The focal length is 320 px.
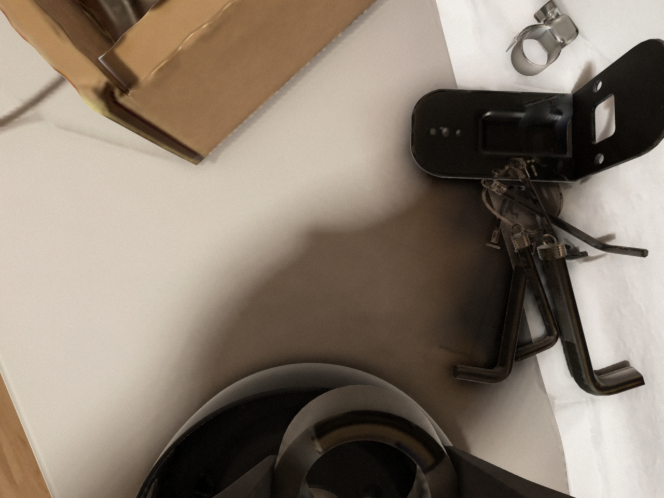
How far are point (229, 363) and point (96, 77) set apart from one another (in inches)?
4.95

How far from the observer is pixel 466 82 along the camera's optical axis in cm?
15.5

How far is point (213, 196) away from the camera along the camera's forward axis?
6.18 inches

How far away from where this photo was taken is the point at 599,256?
0.515 ft

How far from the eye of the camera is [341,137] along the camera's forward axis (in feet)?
0.513

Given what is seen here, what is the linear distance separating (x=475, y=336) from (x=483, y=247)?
44mm

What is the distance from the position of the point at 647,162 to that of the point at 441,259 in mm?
110

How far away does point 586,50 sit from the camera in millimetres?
155

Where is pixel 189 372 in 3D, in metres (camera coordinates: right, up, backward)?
(-0.070, -0.061, -0.159)

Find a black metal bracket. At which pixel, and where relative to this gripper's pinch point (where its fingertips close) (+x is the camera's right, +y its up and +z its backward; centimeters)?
(476, 144), offset (5.8, 11.7, -4.9)

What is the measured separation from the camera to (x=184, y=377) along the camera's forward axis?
0.159 meters

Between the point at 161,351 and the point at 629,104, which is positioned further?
the point at 161,351

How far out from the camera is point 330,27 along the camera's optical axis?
144 millimetres

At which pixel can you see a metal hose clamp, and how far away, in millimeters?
[553,33], 146 millimeters

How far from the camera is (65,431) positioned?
0.159m

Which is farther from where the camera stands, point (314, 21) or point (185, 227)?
point (185, 227)

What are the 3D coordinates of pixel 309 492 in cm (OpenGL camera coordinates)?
(-0.7, -7.7, -10.2)

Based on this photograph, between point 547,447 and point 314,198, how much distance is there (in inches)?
6.62
